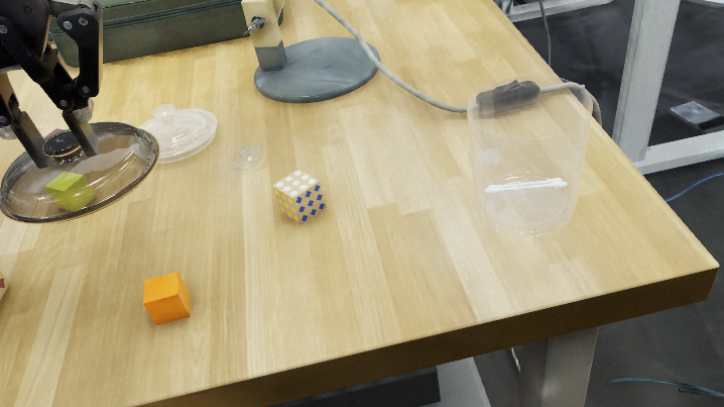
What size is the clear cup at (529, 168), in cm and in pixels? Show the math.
Real span ~ 12.5 cm
Edges: (529, 74), (529, 239)
Span in pixels = 239 - 74 = 165 px
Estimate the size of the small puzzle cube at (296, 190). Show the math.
Real span ~ 4.1 cm
Edges: (286, 175), (313, 216)
Span in pixels = sqrt((313 - 286)**2 + (216 - 175)**2) = 49 px
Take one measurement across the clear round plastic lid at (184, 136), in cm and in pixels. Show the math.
Real span ~ 6.1 cm
Edges: (167, 104), (194, 154)
Span in pixels = sqrt((194 - 167)**2 + (154 - 104)**2) = 57 px
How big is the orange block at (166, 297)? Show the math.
Real span ~ 3.5 cm
Edges: (161, 275), (172, 320)
Span in pixels = sqrt((172 - 161)**2 + (320 - 275)**2) = 46 px
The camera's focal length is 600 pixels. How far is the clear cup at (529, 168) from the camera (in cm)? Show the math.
Distance = focal length * real span / span in pixels = 600 * 12.5 / 165 = 45.5 cm
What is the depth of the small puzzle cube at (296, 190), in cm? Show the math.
Distance = focal length * real span / span in pixels = 600 * 4.1 / 49 = 50.2 cm
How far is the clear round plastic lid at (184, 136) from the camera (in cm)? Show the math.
Distance = focal length * real span / span in pixels = 600 * 6.1 / 57 = 64.2 cm
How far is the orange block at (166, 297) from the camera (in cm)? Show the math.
Distance = focal length * real span / span in pixels = 600 * 3.5 / 46 = 45.7 cm
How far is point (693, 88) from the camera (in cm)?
193.6
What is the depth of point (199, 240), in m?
0.513
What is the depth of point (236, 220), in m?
0.526
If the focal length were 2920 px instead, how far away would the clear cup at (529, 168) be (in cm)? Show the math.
Distance = focal length * real span / span in pixels = 2920 * 12.5 / 165 = 221.2 cm
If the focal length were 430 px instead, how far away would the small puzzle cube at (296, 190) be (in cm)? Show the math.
Distance = focal length * real span / span in pixels = 430 * 4.1 / 49 = 36.0 cm
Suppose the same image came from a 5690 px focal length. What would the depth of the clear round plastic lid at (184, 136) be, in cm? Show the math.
Distance = focal length * real span / span in pixels = 5690 * 6.1 / 57 = 608.9 cm
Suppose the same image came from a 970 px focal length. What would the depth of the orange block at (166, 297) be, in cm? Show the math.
Distance = focal length * real span / span in pixels = 970 * 3.5 / 46 = 73.8 cm
